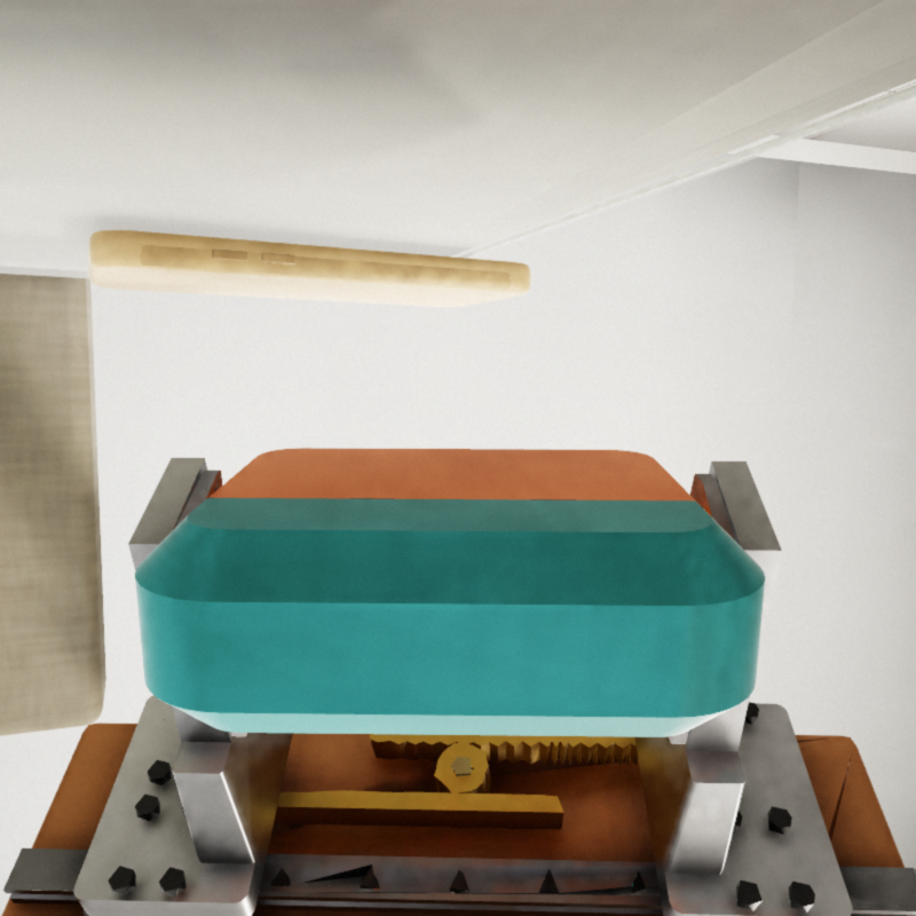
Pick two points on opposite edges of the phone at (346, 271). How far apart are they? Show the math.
True span ≈ 14.7 cm
Opposite edges: (88, 258), (531, 281)
Span in the image = √((531 − 88)² + (281 − 258)²) = 444 px
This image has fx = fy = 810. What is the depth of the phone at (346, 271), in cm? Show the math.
Depth = focal length × true span ÷ span in the image = 810 × 14.7 ÷ 444 = 26.8 cm
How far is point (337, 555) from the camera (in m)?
0.072
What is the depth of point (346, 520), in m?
0.076
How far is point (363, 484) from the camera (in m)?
0.089
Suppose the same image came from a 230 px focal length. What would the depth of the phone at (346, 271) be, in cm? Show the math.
Depth = focal length × true span ÷ span in the image = 230 × 14.7 ÷ 444 = 7.6 cm
